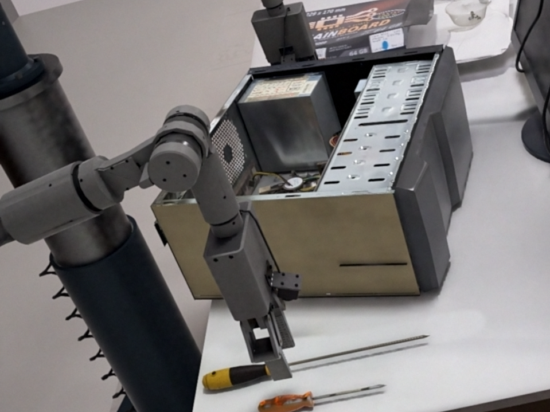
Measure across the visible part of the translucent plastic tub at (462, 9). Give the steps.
True span ≈ 8.2 cm
Opposite edges: (448, 15), (486, 7)
Span in the image = √((486 - 448)² + (15 - 7)²) = 39 px
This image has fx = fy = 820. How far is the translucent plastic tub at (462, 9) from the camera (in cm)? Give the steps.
Distance from the camera = focal length · true span / span in the image = 820 · 8.2 / 39 = 172.4 cm
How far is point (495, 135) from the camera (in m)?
1.463
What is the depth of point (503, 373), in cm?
100.8
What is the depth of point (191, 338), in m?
1.538
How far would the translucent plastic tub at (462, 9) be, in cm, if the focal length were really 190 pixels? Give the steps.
Distance from the camera = focal length · true span / span in the image = 190 · 8.2 / 39 = 39.9 cm
